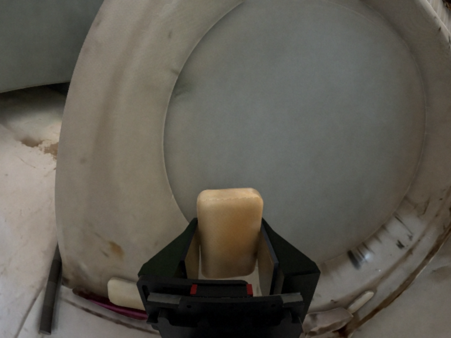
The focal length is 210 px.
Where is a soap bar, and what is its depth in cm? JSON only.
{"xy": [239, 209], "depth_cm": 14.3}
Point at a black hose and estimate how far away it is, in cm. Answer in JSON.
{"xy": [48, 319], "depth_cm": 12.3}
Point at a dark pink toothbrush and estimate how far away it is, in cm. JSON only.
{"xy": [100, 301], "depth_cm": 19.0}
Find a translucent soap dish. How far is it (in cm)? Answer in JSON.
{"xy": [333, 319], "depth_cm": 24.7}
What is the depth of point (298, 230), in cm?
28.0
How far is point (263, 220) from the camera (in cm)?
16.6
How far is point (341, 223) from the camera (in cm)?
28.4
